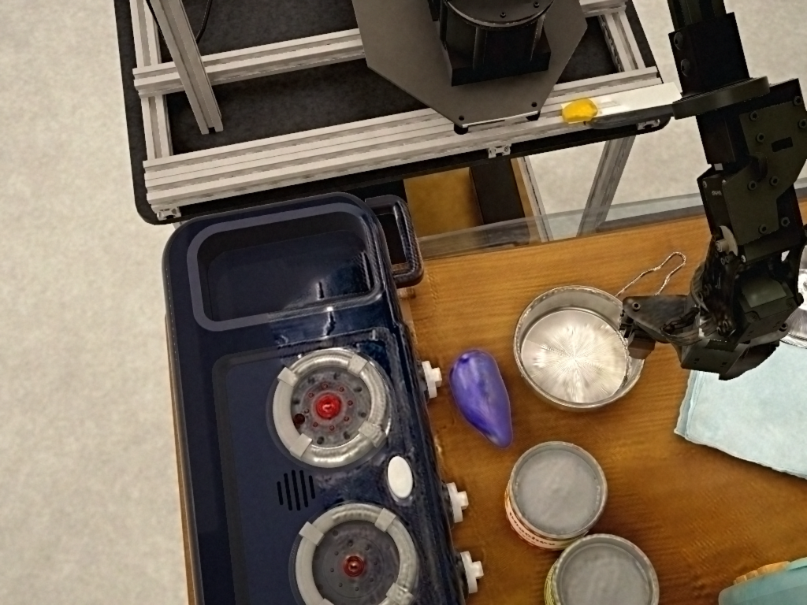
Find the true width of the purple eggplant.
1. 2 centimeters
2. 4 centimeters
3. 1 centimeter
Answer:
2
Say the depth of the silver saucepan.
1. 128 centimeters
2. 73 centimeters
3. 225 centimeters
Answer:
2
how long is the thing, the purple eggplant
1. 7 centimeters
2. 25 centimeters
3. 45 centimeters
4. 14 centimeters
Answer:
1
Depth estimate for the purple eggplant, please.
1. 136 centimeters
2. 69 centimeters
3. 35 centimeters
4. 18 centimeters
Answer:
2
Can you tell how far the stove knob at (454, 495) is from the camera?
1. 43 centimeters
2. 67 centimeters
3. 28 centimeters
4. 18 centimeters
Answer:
2
